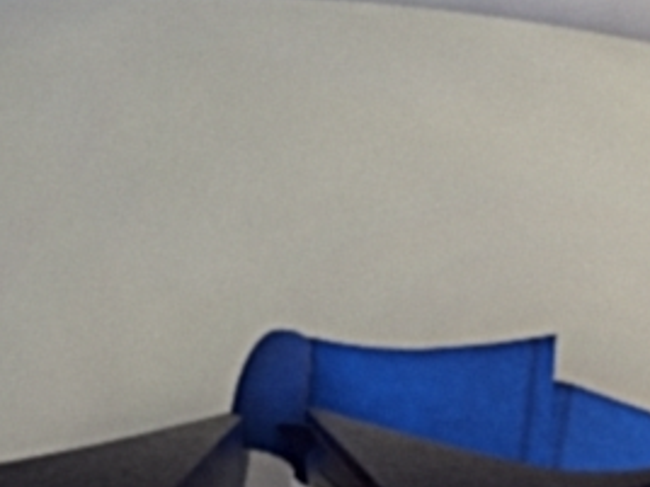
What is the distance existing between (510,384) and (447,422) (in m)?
0.020

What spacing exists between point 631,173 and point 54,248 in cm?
33.4

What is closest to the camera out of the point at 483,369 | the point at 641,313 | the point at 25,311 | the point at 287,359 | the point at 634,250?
the point at 287,359

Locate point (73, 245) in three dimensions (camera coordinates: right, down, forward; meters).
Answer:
(-0.118, 0.004, 0.237)

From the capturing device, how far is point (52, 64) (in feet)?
1.070

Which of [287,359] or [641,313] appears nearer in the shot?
[287,359]

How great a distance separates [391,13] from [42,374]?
361mm

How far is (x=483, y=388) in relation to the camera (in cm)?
12.7

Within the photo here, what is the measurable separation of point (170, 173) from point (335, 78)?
0.130m

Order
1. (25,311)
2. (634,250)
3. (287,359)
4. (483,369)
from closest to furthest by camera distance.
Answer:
(287,359)
(483,369)
(25,311)
(634,250)

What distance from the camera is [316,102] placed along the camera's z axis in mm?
320

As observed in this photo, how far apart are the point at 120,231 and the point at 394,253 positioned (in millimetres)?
130

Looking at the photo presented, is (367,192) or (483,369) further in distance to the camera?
(367,192)

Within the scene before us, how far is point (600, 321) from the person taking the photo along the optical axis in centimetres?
23.5

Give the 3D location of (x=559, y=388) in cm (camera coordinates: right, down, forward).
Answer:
(6.5, 4.2, 13.9)

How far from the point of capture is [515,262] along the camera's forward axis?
0.834 feet

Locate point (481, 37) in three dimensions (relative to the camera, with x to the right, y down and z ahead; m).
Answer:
(0.125, -0.161, 0.395)

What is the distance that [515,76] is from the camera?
363mm

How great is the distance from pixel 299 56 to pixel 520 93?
156 millimetres

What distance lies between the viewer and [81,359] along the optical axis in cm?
20.2

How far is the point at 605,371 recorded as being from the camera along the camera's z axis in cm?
21.8

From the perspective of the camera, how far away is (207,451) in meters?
0.065
